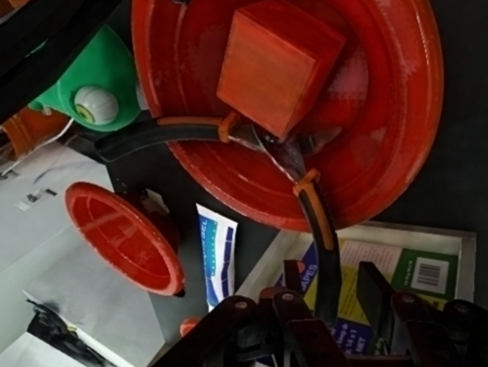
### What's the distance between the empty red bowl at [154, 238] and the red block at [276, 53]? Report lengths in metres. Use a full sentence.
The segment joining the empty red bowl at [154, 238] and the red block at [276, 53] has a length of 0.238 m.

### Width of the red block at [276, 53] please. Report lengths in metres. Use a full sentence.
The red block at [276, 53] has a width of 0.060 m.

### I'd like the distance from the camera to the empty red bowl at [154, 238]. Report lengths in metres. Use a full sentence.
The picture puts the empty red bowl at [154, 238] at a depth of 0.321 m.

